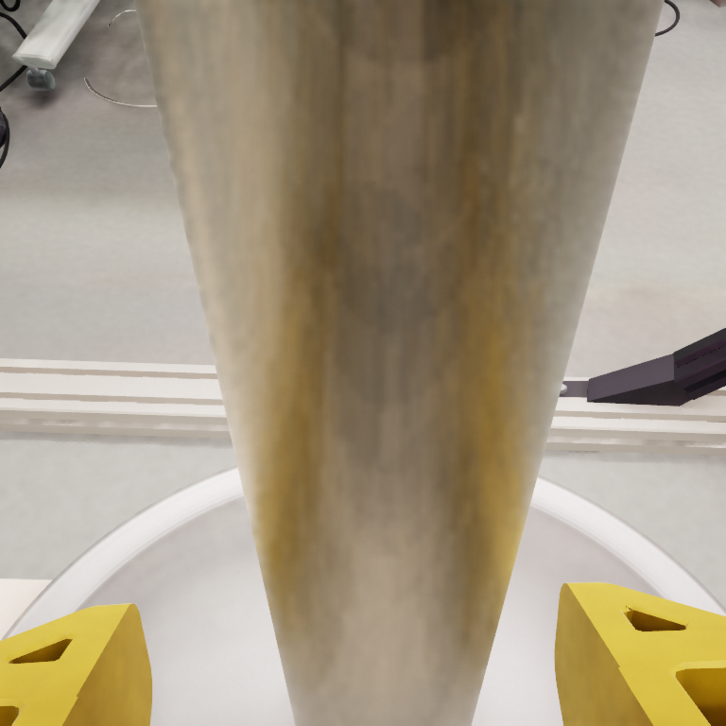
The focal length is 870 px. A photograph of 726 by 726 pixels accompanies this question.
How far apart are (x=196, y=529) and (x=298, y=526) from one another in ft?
0.414

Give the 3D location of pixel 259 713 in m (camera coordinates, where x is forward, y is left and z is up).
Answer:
(0.132, 0.016, -0.053)

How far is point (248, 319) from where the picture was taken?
0.116 feet

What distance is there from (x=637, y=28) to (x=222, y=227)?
0.62 inches

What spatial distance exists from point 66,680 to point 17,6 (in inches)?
66.32

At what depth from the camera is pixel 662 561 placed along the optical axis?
167 millimetres

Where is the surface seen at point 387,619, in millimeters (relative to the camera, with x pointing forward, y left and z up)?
(53, -1, -16)

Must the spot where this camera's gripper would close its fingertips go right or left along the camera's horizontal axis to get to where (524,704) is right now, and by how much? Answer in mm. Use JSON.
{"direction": "right", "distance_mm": 26}

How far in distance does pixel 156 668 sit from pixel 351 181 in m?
0.130

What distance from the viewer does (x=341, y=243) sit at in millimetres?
30

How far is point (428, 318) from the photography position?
0.032 metres

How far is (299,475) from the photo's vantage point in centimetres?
4.3

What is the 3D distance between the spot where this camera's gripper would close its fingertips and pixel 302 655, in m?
0.034

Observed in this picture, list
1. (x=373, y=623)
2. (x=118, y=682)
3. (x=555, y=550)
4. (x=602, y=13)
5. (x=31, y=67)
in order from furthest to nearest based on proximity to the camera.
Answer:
(x=31, y=67) → (x=555, y=550) → (x=118, y=682) → (x=373, y=623) → (x=602, y=13)

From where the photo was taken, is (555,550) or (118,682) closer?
(118,682)

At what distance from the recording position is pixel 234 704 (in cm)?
13.3

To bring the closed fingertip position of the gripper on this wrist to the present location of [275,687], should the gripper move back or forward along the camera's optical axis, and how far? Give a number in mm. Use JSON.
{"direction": "forward", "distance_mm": 39}

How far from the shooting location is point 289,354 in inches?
1.39

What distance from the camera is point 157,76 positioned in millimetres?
30

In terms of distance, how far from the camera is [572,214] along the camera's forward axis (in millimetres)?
31

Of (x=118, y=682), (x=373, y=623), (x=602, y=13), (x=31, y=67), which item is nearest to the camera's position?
(x=602, y=13)

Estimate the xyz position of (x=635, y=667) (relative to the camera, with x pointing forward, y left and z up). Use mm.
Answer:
(73, -23, -26)

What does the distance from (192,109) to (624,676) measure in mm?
61

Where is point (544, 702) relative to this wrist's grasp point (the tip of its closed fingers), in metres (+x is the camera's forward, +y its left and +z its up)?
(0.038, -0.029, -0.024)

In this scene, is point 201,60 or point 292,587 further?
point 292,587

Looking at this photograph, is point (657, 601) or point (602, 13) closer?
point (602, 13)
